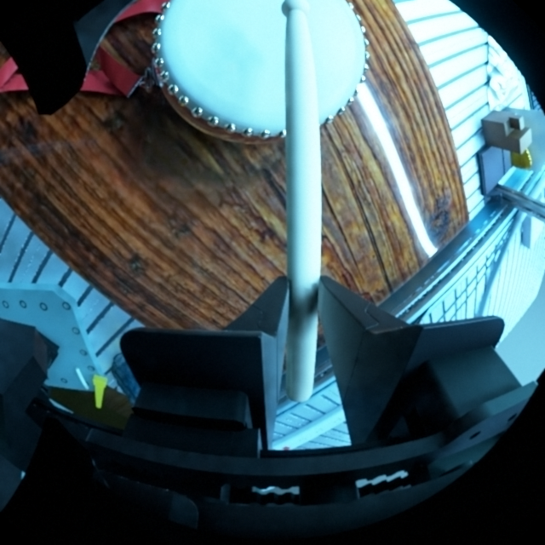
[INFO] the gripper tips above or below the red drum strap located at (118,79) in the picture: Below.
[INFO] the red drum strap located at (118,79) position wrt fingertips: Left: 168 millimetres, up: 157 millimetres, forward: 132 millimetres.
